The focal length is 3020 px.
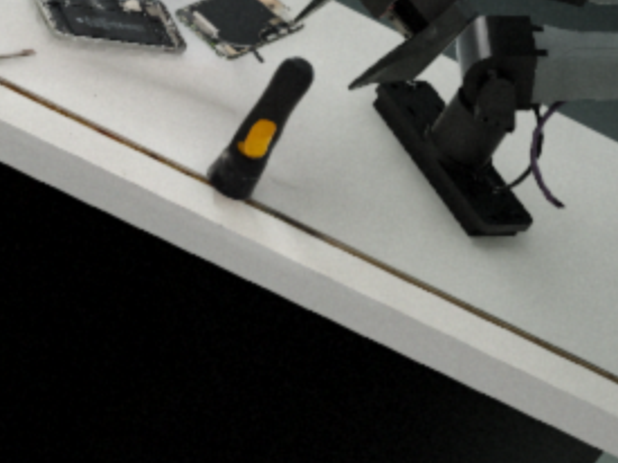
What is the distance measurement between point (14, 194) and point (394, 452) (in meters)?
0.442

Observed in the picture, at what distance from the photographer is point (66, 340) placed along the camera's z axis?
2811 mm

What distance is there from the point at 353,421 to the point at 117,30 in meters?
0.427

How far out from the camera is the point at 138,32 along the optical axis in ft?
9.190

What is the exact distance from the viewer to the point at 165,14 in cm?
285.0

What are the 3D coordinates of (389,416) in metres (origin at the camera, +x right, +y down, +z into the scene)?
(0.076, 0.173, 2.830)

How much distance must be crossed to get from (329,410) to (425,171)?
245mm

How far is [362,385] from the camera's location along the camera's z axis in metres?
2.811

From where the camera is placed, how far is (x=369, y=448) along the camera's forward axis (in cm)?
285.3

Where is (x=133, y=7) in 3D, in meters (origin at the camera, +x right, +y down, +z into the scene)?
(-0.164, -0.210, 2.829)

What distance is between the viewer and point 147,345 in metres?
2.806

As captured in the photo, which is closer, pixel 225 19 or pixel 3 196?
pixel 3 196

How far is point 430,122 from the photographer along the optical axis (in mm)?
2901

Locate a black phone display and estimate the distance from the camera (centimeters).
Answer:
(237, 14), 291.7 centimeters

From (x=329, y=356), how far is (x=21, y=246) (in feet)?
0.991

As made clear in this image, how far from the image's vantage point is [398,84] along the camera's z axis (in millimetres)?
2925
